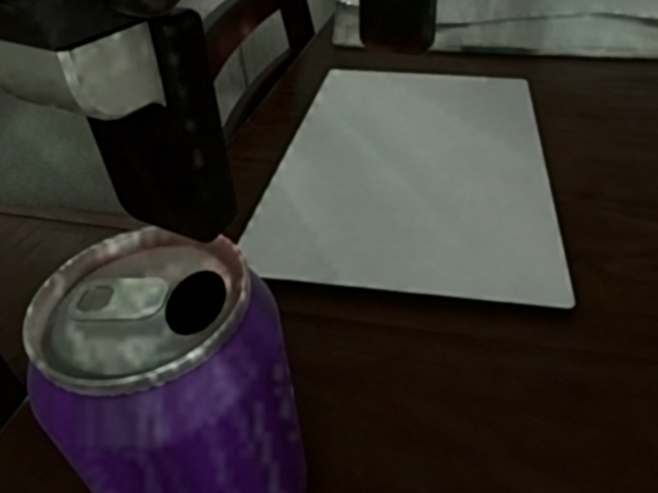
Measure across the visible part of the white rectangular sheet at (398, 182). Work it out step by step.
Physical span ≈ 19.9 cm
Edges: (276, 170), (552, 198)
Apparent span = √((552 − 276)² + (198 − 170)²) = 277 px
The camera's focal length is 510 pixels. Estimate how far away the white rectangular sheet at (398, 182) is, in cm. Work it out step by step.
Distance = focal length × physical span / apparent span = 510 × 19.9 / 277 = 36.6 cm
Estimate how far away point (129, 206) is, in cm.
9.0
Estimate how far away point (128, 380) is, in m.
0.112
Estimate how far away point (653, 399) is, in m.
0.241
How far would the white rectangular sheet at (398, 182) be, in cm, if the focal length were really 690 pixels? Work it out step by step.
Distance = focal length × physical span / apparent span = 690 × 19.9 / 277 = 49.6 cm
